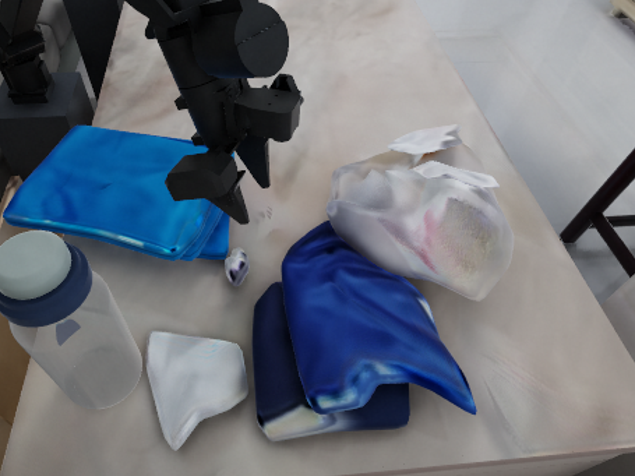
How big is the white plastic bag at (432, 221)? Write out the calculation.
Actual size ≈ 17.1 cm
Edges: (363, 256), (493, 192)
Size in pixels = √((493 − 363)² + (256 − 192)²) = 145 px
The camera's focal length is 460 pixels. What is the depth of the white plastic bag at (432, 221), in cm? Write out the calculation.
Depth = focal length × actual size / size in pixels = 460 × 17.1 / 145 = 54.2 cm
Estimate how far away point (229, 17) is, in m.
0.364
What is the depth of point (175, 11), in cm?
38.5
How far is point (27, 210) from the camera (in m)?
0.568
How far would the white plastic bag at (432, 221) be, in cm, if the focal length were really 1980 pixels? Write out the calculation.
Depth = focal length × actual size / size in pixels = 1980 × 17.1 / 145 = 233.5 cm
